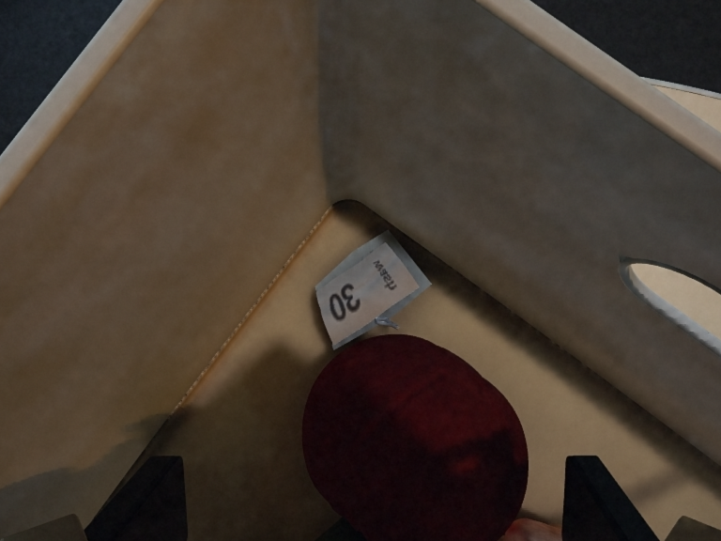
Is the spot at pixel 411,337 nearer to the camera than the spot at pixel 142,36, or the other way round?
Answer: the spot at pixel 142,36
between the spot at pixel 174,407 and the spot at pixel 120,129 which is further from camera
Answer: the spot at pixel 174,407
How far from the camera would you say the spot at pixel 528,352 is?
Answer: 22.8 cm
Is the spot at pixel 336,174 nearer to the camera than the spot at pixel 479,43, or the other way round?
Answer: the spot at pixel 479,43
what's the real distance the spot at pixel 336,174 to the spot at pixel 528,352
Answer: 10.7 cm
